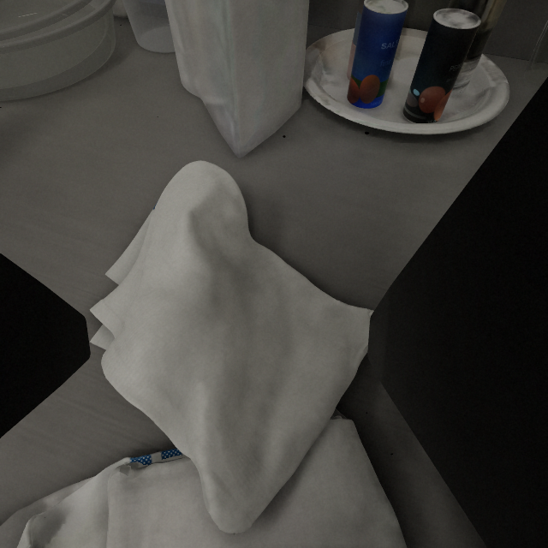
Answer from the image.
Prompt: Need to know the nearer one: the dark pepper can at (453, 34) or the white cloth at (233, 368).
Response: It's the white cloth.

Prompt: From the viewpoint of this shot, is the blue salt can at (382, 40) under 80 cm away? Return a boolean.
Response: True

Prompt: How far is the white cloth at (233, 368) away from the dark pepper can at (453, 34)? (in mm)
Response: Roughly 328 mm.

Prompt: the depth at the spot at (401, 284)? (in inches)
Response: Around 3 in.

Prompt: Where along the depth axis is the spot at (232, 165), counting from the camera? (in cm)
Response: The camera is 34 cm from the spot at (232, 165).

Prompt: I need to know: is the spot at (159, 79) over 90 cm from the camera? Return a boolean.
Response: False

